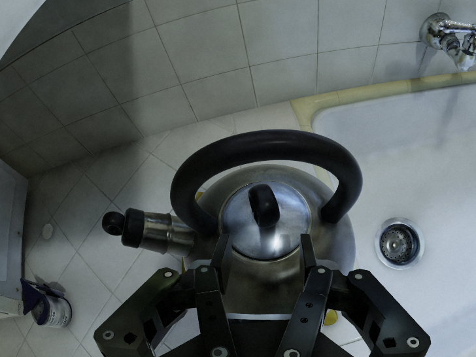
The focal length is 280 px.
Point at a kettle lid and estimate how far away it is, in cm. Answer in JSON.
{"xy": [267, 229], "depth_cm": 22.3}
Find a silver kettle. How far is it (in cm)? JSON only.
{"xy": [200, 240], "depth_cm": 23.5}
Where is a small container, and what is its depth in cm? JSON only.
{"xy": [39, 306], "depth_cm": 29.4}
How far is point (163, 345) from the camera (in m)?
0.306
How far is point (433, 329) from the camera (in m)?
0.418
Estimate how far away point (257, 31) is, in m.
0.358
